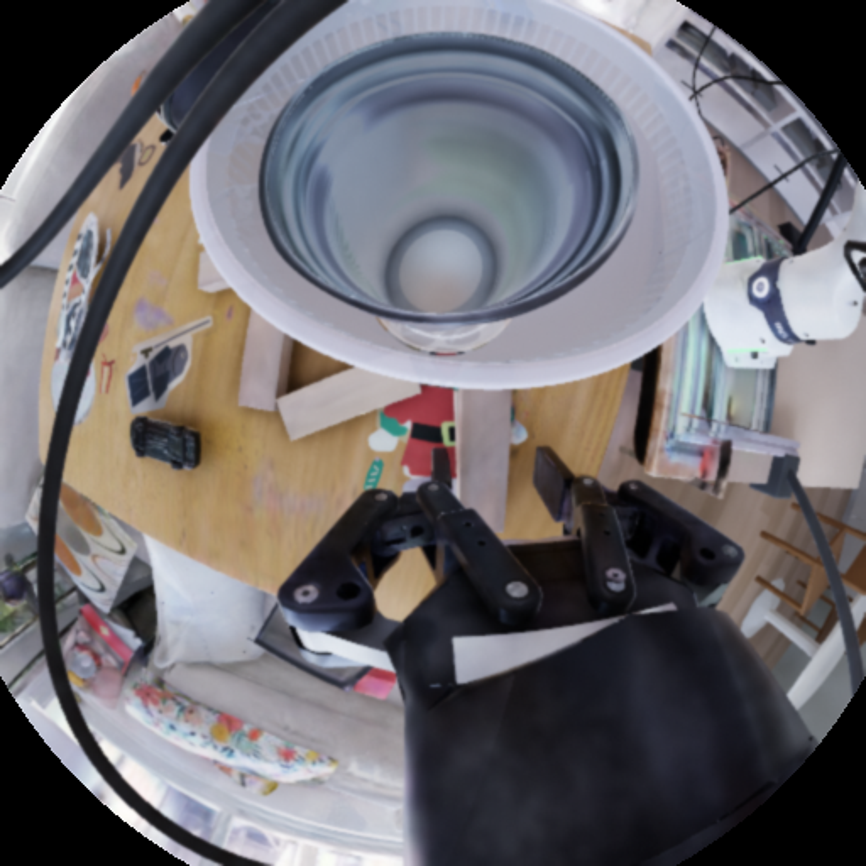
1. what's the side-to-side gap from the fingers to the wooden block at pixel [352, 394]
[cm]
That's 7.0 centimeters to the left.
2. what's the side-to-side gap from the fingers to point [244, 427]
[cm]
That's 14.4 centimeters to the left.
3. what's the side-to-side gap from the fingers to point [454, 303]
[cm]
That's 1.7 centimeters to the left.
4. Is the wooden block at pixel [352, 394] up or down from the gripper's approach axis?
Move up.
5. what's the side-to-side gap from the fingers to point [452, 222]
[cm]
That's 1.7 centimeters to the left.
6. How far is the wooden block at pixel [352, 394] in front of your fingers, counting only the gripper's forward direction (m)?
Around 0.016 meters to go.
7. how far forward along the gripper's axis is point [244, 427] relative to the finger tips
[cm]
2.7 centimeters in the pointing direction.
